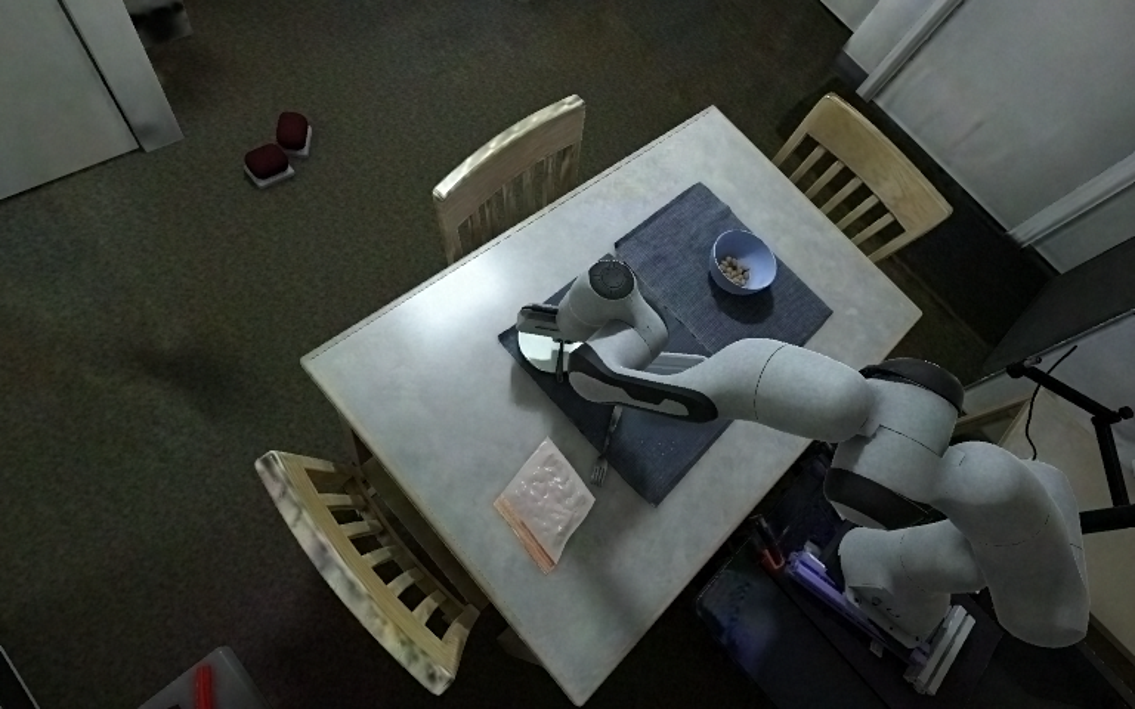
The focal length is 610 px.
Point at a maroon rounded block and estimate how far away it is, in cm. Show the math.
Pixel: (271, 170)
Endpoints: (248, 174), (286, 155)
Apparent span = √((286 - 248)² + (174 - 155)²) = 42 px
Actual span ≈ 14.4 cm
Distance from the camera = focal length × actual span / apparent span = 610 × 14.4 / 42 = 209.1 cm
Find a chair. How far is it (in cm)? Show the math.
Pixel: (315, 513)
Endpoints: (298, 455), (460, 656)
Apparent span = √((460 - 298)² + (656 - 455)²) = 258 px
Actual span ≈ 40.6 cm
Distance from the camera = focal length × actual span / apparent span = 610 × 40.6 / 258 = 96.0 cm
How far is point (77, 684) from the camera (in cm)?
140.3
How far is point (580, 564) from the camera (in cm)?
105.4
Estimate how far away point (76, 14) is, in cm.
150.2
